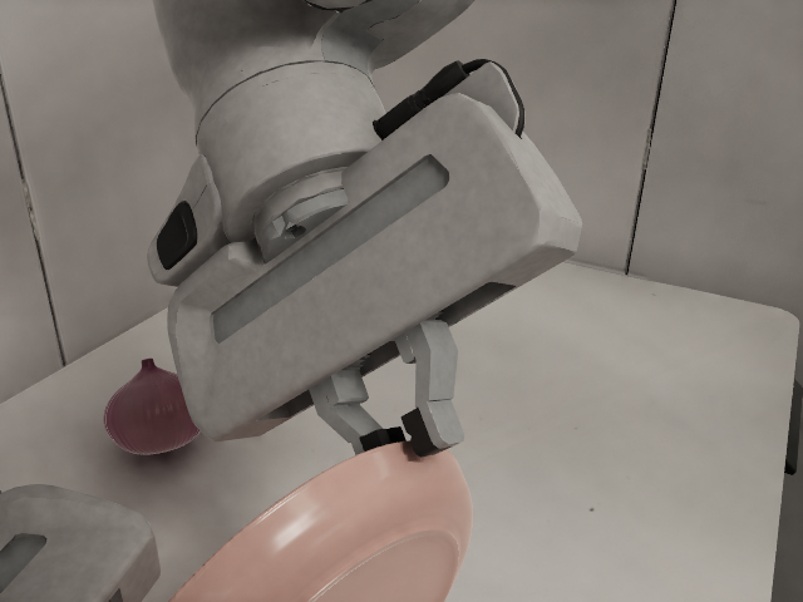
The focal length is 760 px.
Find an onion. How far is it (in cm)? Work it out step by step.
Pixel: (137, 409)
Edges: (131, 378), (161, 452)
Size in pixels = √((161 − 131)² + (452 − 378)²) = 80 px
Actual size ≈ 6.0 cm
Depth = focal length × actual size / size in pixels = 760 × 6.0 / 80 = 57.0 cm
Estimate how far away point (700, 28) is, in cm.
76.0
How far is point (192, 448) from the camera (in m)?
0.596
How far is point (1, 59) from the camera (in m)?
0.575
